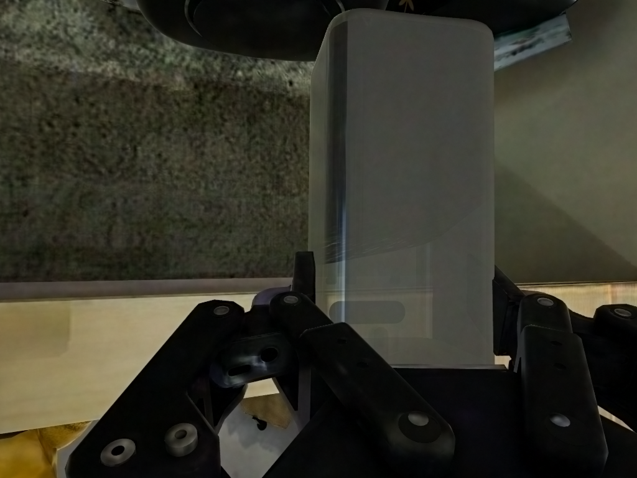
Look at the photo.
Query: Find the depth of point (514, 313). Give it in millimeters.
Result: 131
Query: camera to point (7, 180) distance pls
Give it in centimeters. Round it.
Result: 46
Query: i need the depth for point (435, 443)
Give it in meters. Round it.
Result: 0.07
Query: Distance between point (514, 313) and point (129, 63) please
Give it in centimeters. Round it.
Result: 53
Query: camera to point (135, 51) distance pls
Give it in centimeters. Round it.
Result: 52
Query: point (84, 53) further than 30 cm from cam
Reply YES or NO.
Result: YES.
